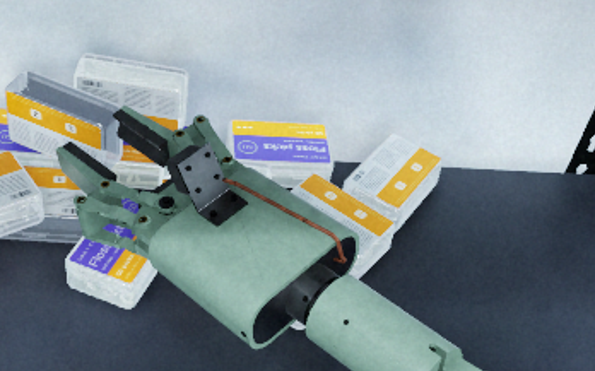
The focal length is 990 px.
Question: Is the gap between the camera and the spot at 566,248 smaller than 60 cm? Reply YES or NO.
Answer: NO.

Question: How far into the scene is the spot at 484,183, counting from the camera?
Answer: 89.2 cm.

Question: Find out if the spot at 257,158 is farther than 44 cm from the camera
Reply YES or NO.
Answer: YES.

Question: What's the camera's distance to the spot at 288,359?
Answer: 71.9 cm.

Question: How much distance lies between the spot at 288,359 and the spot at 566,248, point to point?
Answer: 28.1 cm.

